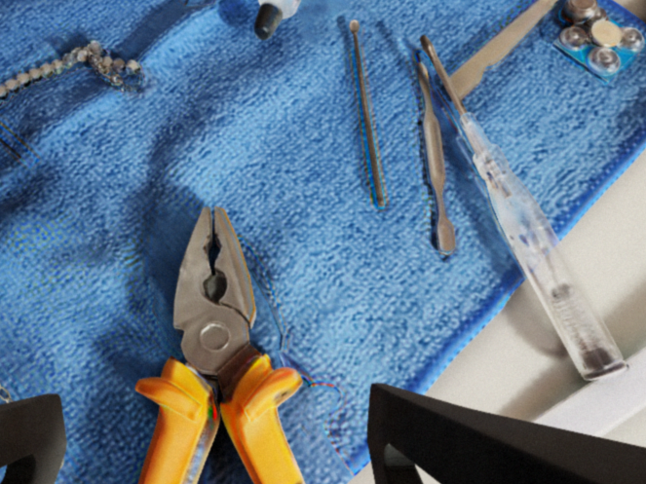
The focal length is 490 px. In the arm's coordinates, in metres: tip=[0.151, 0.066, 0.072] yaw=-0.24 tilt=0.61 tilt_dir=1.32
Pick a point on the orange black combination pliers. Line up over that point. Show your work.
Orange black combination pliers: at (185, 389)
Going straight down, the gripper lands at: (225, 423)
Offset right in the image ≈ -0.012 m
Offset up in the image ≈ 0.010 m
Image right, in the arm's axes = (cos(yaw), sin(yaw)) = (cos(-0.24), sin(-0.24)) = (0.971, -0.238)
Image up, in the arm's axes = (-sin(yaw), cos(yaw)) = (0.238, 0.971)
Move = offset right × image right + offset up × image up = -0.012 × (0.971, -0.238) + 0.010 × (0.238, 0.971) = (-0.009, 0.013) m
New position = tip + move = (0.151, 0.066) + (-0.009, 0.013) = (0.142, 0.079) m
Distance to move = √((-0.009)² + 0.013²) = 0.016 m
Lined up already (within 0.02 m)? 0.016 < 0.02, so yes
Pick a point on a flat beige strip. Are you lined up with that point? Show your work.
Flat beige strip: at (472, 79)
Going straight down, the gripper lands at: (225, 423)
Offset right in the image ≈ 0.093 m
Offset up in the image ≈ 0.130 m
Image right, in the arm's axes = (cos(yaw), sin(yaw)) = (cos(-0.24), sin(-0.24)) = (0.971, -0.238)
Image up, in the arm's axes = (-sin(yaw), cos(yaw)) = (0.238, 0.971)
Move = offset right × image right + offset up × image up = 0.093 × (0.971, -0.238) + 0.130 × (0.238, 0.971) = (0.121, 0.104) m
New position = tip + move = (0.151, 0.066) + (0.121, 0.104) = (0.272, 0.170) m
Distance to move = √(0.121² + 0.104²) = 0.160 m
Lined up (within 0.02 m)? 0.160 ≥ 0.02, so no
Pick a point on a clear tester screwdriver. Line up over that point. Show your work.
Clear tester screwdriver: at (536, 232)
Going straight down, the gripper lands at: (225, 423)
Offset right in the image ≈ 0.099 m
Offset up in the image ≈ 0.060 m
Image right, in the arm's axes = (cos(yaw), sin(yaw)) = (cos(-0.24), sin(-0.24)) = (0.971, -0.238)
Image up, in the arm's axes = (-sin(yaw), cos(yaw)) = (0.238, 0.971)
Move = offset right × image right + offset up × image up = 0.099 × (0.971, -0.238) + 0.060 × (0.238, 0.971) = (0.110, 0.035) m
New position = tip + move = (0.151, 0.066) + (0.110, 0.035) = (0.261, 0.101) m
Distance to move = √(0.110² + 0.035²) = 0.115 m
Lined up already (within 0.02 m)? 0.115 ≥ 0.02, so no
